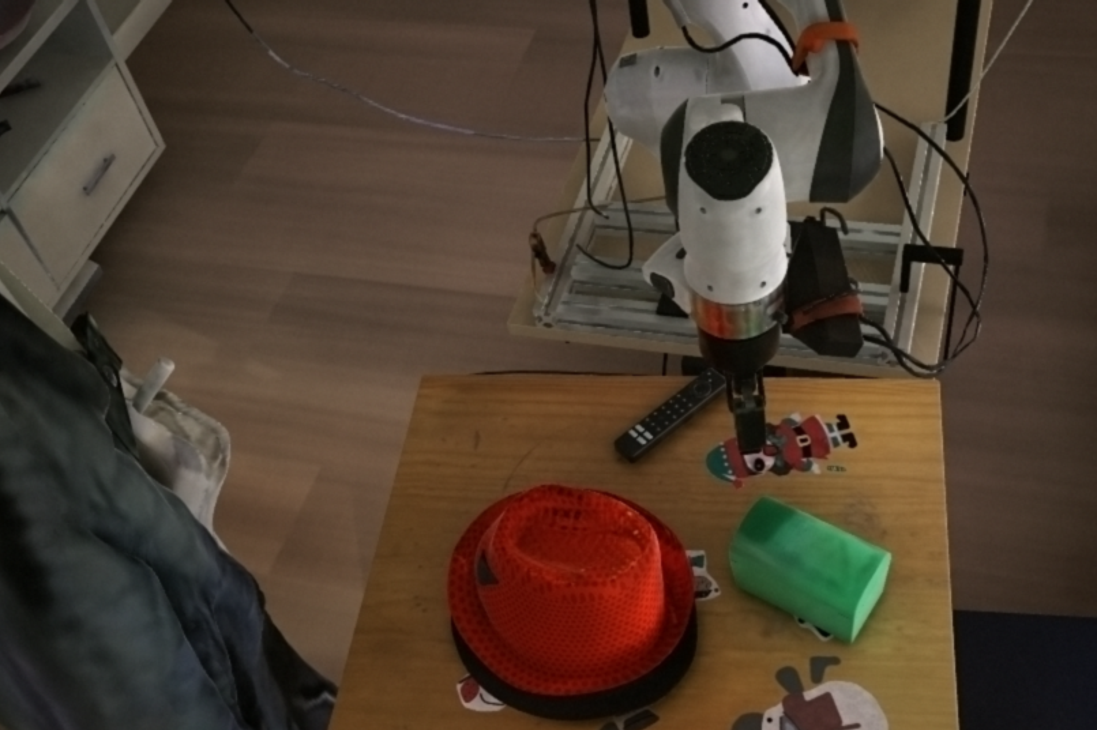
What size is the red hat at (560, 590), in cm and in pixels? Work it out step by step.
Actual span ≈ 24.3 cm
Edges: (448, 573), (690, 610)
Apparent span = √((690 − 448)² + (610 − 573)²) = 245 px
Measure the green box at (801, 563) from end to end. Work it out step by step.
Actual span ≈ 14.8 cm
Edges: (735, 531), (876, 601)
Apparent span = √((876 − 735)² + (601 − 531)²) = 157 px
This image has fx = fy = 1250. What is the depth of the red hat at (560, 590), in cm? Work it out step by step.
Distance from the camera = focal length × actual span / apparent span = 1250 × 24.3 / 245 = 124.0 cm
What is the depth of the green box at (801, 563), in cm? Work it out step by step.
Distance from the camera = focal length × actual span / apparent span = 1250 × 14.8 / 157 = 117.8 cm
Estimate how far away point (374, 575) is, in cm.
133.2
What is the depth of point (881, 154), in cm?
104.0
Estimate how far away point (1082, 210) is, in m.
2.835
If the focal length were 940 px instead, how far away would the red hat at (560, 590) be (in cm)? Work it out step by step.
Distance from the camera = focal length × actual span / apparent span = 940 × 24.3 / 245 = 93.2 cm
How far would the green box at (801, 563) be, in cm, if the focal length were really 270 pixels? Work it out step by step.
Distance from the camera = focal length × actual span / apparent span = 270 × 14.8 / 157 = 25.5 cm
